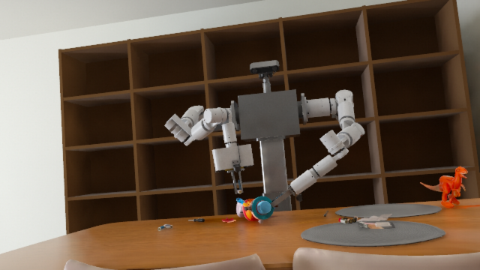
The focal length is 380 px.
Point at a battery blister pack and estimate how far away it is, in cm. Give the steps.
Location: (376, 225)
Edge pixels: (357, 225), (394, 225)
Size in pixels = 394 - 357 = 37 px
True size ≈ 10.9 cm
Depth = focal length · true size / size in pixels = 380 · 10.9 / 37 = 111.9 cm
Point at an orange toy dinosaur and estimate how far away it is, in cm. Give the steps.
Location: (445, 180)
Edge pixels: (443, 175), (454, 203)
Size in pixels = √((454 - 443)² + (203 - 175)²) = 30 px
True size ≈ 11.7 cm
Depth = focal length · true size / size in pixels = 380 · 11.7 / 30 = 148.2 cm
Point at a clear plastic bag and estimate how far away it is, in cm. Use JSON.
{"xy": [375, 218], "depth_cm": 128.9}
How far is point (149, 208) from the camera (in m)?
3.041
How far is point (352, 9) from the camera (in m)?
2.715
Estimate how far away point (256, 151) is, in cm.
310.7
